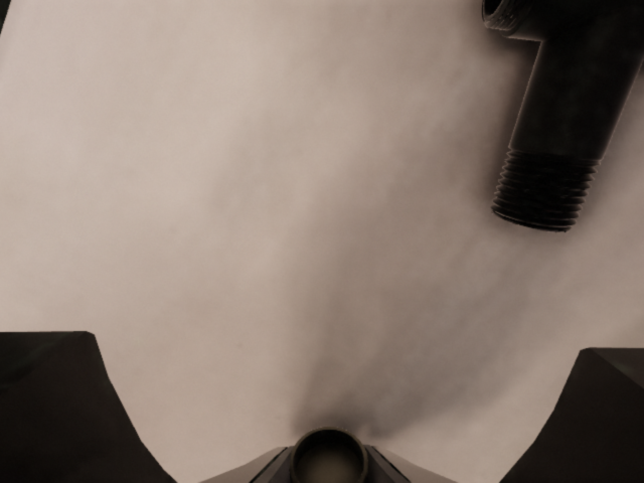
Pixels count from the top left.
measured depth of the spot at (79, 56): 9 centimeters
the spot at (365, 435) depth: 13 centimeters
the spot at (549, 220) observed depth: 8 centimeters
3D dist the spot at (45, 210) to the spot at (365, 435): 14 centimeters
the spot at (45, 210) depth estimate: 11 centimeters
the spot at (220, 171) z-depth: 10 centimeters
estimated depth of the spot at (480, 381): 12 centimeters
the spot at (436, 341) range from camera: 12 centimeters
